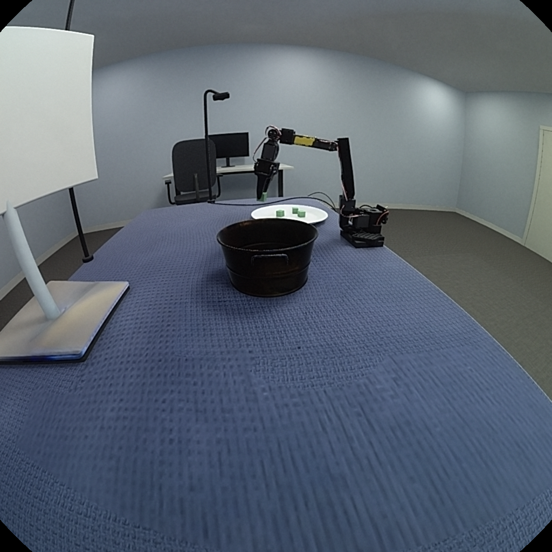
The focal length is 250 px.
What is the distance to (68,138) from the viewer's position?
29.5 centimetres

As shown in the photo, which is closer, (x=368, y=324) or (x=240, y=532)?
(x=240, y=532)

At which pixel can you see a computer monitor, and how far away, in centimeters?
(62,114), 26.3 centimeters

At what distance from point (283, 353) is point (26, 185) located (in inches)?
18.45

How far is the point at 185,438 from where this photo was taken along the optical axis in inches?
7.61

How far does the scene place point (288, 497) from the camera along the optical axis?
0.15 meters

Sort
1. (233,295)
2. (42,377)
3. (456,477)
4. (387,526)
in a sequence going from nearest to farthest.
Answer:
(387,526)
(456,477)
(42,377)
(233,295)

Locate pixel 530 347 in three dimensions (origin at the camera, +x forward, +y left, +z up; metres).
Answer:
(1.048, -1.730, -0.489)

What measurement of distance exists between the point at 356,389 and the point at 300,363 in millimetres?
72

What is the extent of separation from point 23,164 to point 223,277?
1.378 ft

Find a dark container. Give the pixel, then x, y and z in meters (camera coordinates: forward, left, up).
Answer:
[260,254], at (0.359, 0.023, 0.030)

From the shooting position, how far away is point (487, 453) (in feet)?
0.47

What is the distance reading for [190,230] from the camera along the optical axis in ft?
2.39

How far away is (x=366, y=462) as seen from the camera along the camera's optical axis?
0.557 feet

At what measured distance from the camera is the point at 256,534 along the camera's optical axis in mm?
118

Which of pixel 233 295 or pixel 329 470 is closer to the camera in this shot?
pixel 329 470

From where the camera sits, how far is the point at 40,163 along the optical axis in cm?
25.7

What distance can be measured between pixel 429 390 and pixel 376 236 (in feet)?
1.41

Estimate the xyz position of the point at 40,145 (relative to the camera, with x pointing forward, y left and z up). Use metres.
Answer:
(0.244, 0.383, 0.212)
